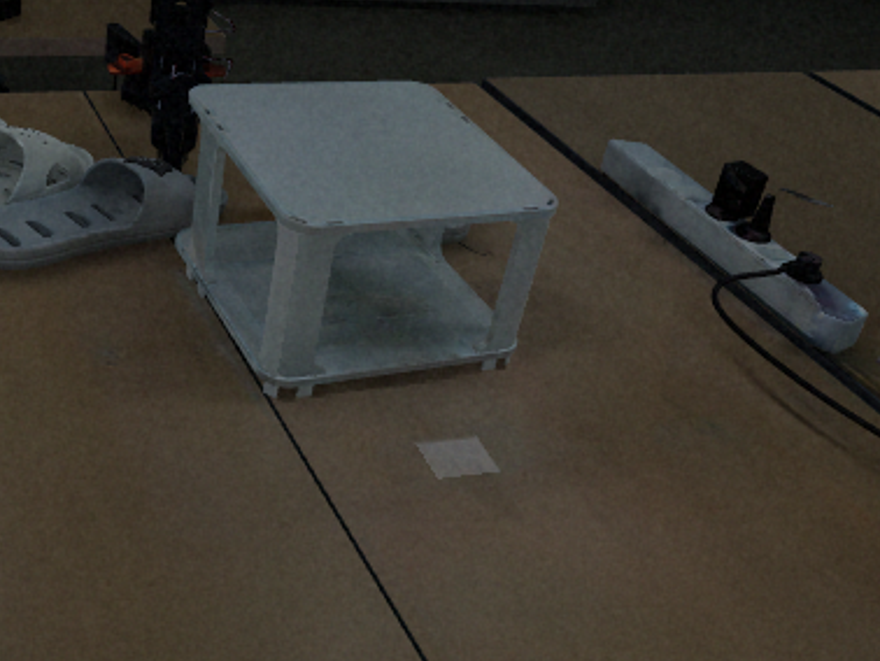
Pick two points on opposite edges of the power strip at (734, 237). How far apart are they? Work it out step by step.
Real span ≈ 9.2 cm
Endpoints: (712, 265), (771, 195)
Span in pixels = √((771 - 712)² + (265 - 195)²) = 92 px
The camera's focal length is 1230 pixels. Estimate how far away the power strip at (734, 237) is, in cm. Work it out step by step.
Depth = focal length × real span / span in pixels = 1230 × 9.2 / 92 = 123.0 cm
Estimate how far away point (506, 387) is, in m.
1.06
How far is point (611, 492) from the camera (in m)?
0.96
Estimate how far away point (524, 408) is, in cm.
103.8
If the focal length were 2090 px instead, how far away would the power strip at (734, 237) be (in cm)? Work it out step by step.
Depth = focal length × real span / span in pixels = 2090 × 9.2 / 92 = 209.0 cm
